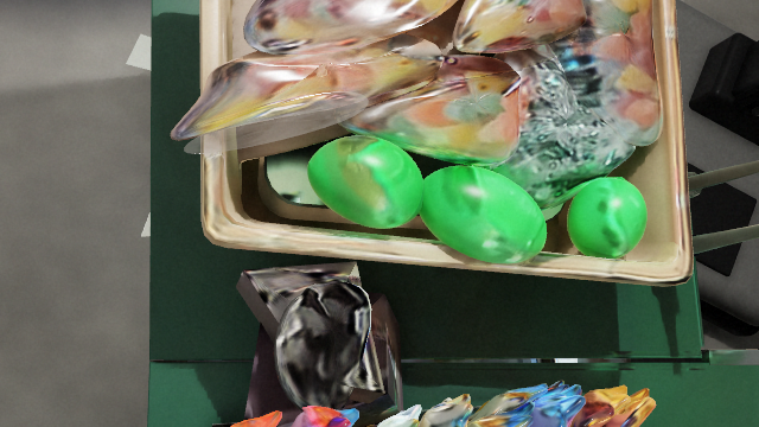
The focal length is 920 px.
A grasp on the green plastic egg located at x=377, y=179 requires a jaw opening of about 2.3 inches.
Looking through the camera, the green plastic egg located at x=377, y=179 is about 16.8 inches away.
